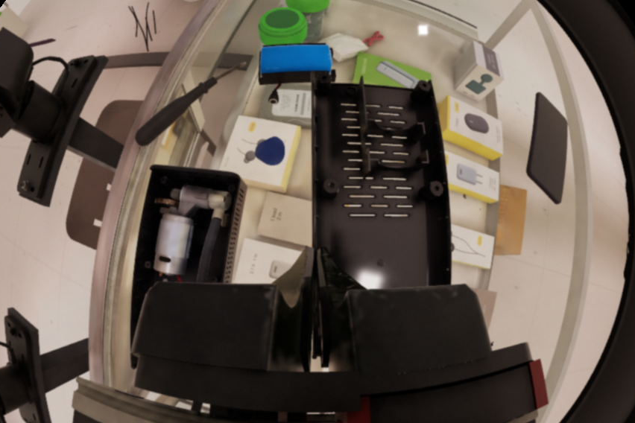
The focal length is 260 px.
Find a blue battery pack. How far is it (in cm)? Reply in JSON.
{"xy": [302, 60], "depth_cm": 21.6}
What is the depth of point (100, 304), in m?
0.211
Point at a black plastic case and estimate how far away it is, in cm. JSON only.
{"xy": [404, 246], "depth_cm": 15.9}
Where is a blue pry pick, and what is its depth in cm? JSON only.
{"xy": [270, 154], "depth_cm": 22.9}
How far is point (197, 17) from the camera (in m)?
0.242
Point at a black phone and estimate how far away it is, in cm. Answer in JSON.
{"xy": [551, 125], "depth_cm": 24.2}
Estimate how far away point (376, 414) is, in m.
0.026
